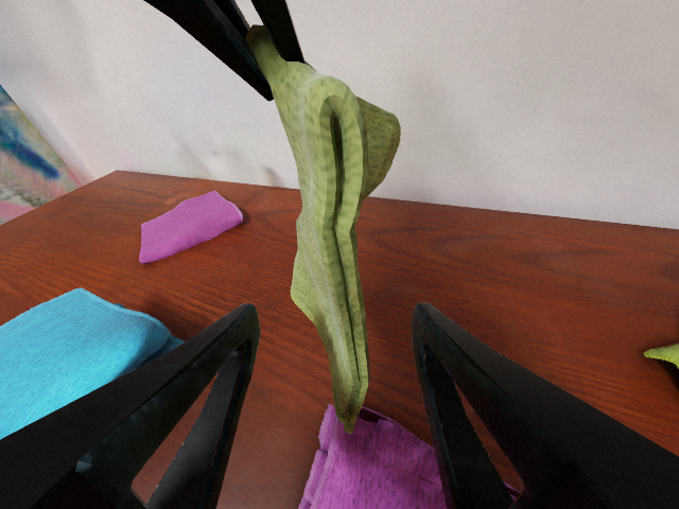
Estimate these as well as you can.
How far is the folded green cloth @ (x=342, y=162) from where the picture was taken? (in inches) Reply in plain English.
Maybe 2.3 in.
How far is pixel (x=11, y=322) from where the picture was taken? (in inches) Reply in plain English.
Maybe 8.7 in.
How far is the purple cloth @ (x=191, y=231) from where the picture was taken? (in inches) Reply in plain English.
Maybe 15.7 in.
How far is pixel (x=663, y=320) from where the picture was taken? (in inches) Reply in plain English.
Maybe 9.8 in.
